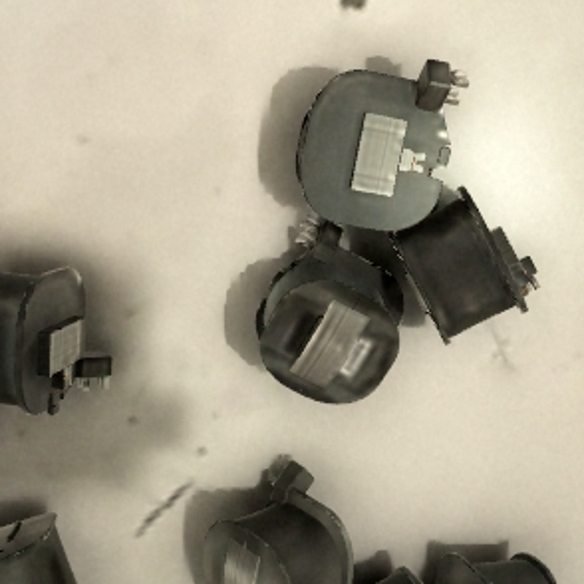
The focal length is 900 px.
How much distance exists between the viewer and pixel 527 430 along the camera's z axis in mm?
239

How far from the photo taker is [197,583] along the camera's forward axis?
23.3 centimetres

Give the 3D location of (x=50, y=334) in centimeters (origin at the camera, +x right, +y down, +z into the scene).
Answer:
(-5.0, 0.9, 18.7)

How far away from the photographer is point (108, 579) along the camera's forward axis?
0.230 metres

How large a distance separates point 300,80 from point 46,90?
59mm

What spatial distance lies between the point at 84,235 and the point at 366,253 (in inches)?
2.70

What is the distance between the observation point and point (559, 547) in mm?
246

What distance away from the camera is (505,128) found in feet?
0.735

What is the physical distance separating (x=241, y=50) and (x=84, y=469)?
4.29 inches

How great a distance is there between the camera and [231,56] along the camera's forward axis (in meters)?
0.212

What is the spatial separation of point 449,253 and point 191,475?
0.285ft

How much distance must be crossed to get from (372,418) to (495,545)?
0.168ft

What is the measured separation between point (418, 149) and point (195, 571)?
121mm

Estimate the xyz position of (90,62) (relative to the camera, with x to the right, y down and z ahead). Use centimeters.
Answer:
(-4.6, -5.2, 20.8)

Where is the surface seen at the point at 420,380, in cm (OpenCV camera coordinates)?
(3.3, 2.3, 23.2)

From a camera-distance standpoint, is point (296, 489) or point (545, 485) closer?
point (296, 489)

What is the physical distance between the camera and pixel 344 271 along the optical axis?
213mm

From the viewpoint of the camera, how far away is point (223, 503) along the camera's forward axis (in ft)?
0.757

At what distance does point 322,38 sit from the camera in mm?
214
